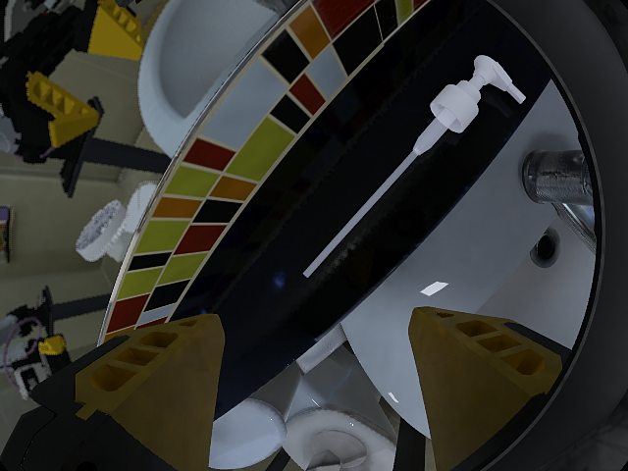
larger camera distance pixel <150, 443> or pixel <132, 232>: Pixel <132, 232>
pixel <458, 89> depth estimate: 13.9cm
closest between pixel <116, 280> and pixel <200, 0>: Pixel <200, 0>
line length pixel <137, 108> to pixel <458, 89>: 18.2cm
pixel <161, 109> range from camera: 9.6cm
lens-to-pixel <137, 108> distance: 8.6cm
